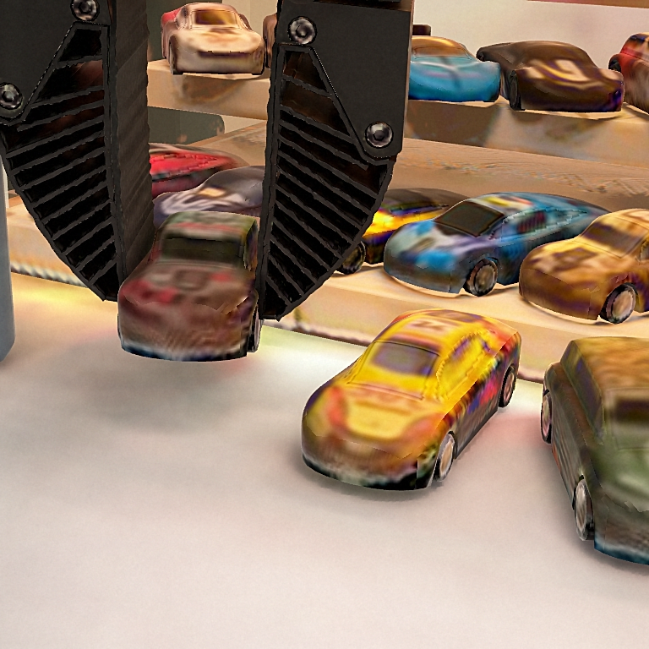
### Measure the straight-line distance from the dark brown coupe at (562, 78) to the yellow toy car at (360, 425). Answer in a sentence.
They're about 5.4 inches apart.

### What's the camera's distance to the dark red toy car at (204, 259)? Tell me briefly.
Somewhere near 9.6 inches.

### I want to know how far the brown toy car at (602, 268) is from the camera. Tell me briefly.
About 10.6 inches from the camera.

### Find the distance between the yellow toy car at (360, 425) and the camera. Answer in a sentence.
It's roughly 8.7 inches from the lens.

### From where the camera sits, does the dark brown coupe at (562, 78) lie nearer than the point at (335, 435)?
no

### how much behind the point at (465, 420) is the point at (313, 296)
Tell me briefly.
Roughly 2.5 inches farther from the camera.

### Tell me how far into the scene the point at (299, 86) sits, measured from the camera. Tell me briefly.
Roughly 9.0 inches.

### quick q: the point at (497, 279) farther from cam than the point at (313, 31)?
yes

